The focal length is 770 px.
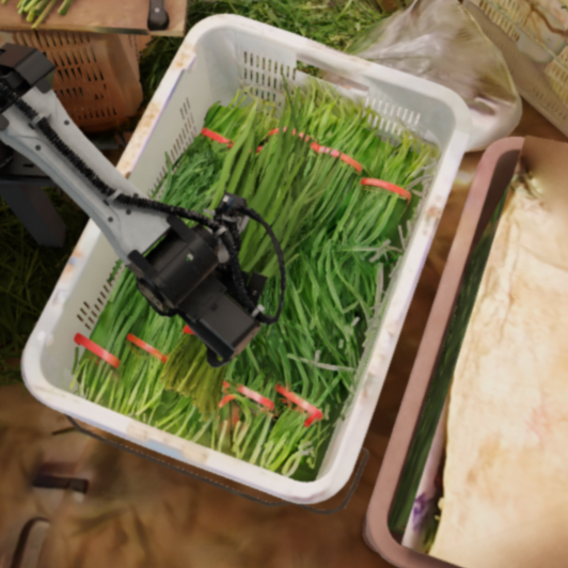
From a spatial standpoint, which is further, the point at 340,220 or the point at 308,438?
the point at 340,220

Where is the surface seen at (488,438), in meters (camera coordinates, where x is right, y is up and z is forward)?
(0.263, -0.199, 0.988)

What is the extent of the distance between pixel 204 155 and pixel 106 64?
257 mm

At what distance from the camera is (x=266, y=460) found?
1.151 metres

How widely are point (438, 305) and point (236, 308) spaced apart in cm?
39.3

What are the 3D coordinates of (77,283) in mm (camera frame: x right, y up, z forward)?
(-292, 1, 1104)

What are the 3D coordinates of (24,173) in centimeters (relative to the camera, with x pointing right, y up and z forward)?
(-37.3, 15.9, 112.5)

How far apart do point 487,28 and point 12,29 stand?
0.915 metres

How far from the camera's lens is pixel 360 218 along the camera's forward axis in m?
1.245

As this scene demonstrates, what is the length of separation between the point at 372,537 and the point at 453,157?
1.865 ft

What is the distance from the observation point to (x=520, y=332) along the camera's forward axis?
1034mm

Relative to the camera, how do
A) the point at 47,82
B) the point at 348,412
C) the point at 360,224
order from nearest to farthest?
the point at 47,82
the point at 348,412
the point at 360,224

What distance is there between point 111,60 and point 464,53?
64.6cm

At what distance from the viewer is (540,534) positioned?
36.70 inches

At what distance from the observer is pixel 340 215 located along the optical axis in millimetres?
1238

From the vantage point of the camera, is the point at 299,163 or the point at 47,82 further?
the point at 299,163

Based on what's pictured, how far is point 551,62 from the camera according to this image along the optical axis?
1.487 meters

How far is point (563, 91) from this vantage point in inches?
59.71

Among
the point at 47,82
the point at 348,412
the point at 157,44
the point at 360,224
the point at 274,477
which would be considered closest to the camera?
the point at 47,82

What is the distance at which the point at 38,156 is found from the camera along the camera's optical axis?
28.76 inches

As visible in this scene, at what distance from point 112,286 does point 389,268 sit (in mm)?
447

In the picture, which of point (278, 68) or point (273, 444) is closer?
point (273, 444)

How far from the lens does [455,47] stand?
1444 mm
